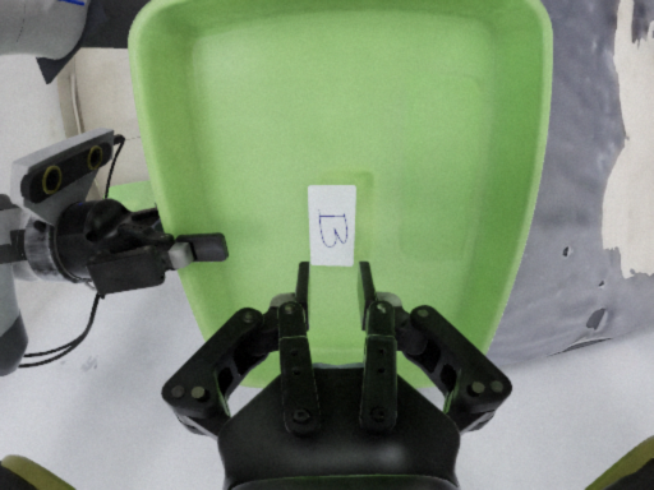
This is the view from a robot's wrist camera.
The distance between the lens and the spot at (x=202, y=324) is 10 inches.
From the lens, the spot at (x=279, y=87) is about 8 inches away.
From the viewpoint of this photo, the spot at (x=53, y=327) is 20 inches away.
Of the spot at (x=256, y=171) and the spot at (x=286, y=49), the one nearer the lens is the spot at (x=286, y=49).
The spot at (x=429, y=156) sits 9 inches from the camera.
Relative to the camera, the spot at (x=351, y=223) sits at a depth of 10 inches.
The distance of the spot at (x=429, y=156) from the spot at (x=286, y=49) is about 5 inches.
